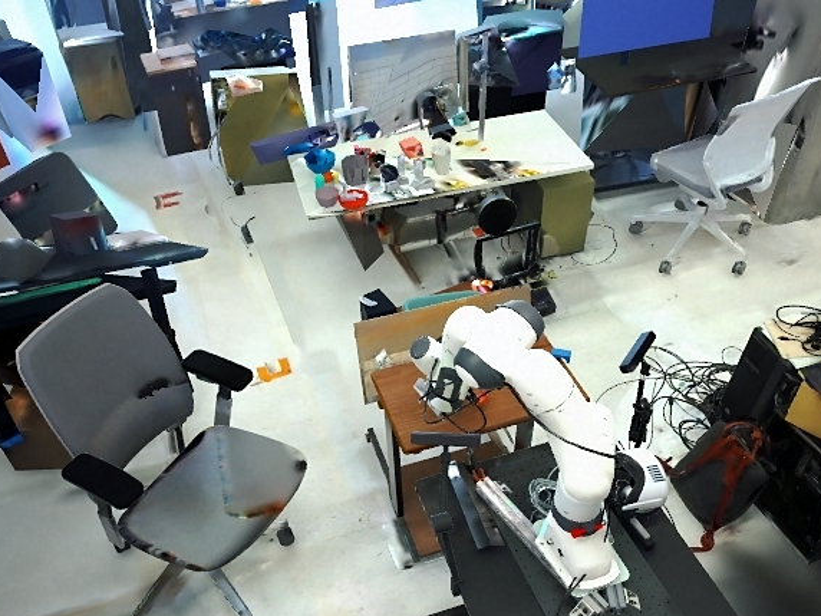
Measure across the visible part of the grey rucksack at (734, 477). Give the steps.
Real size ≈ 36.2 cm
Edge pixels: (680, 499), (773, 462)
Apparent size = √((773 − 680)² + (499 − 462)²) = 100 px
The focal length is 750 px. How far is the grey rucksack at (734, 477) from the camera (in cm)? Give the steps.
Distance = focal length × real size / apparent size = 750 × 36.2 / 100 = 271.5 cm
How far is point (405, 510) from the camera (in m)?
2.838
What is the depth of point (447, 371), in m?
1.778
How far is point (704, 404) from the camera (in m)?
3.150
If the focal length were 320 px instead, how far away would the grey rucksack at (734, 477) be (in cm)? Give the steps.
Distance = focal length × real size / apparent size = 320 × 36.2 / 100 = 115.8 cm
